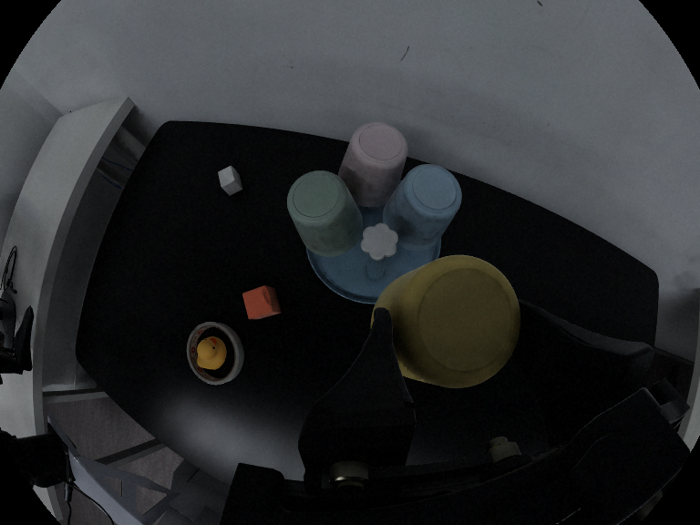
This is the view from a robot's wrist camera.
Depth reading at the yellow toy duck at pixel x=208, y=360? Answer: ~316 mm
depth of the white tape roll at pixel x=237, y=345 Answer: ~325 mm
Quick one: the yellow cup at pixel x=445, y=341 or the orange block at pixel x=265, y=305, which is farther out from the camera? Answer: the orange block
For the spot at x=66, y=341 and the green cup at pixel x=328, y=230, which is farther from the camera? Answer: the spot at x=66, y=341
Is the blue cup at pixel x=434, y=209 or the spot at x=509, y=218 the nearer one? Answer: the blue cup at pixel x=434, y=209
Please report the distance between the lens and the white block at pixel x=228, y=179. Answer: ~366 mm
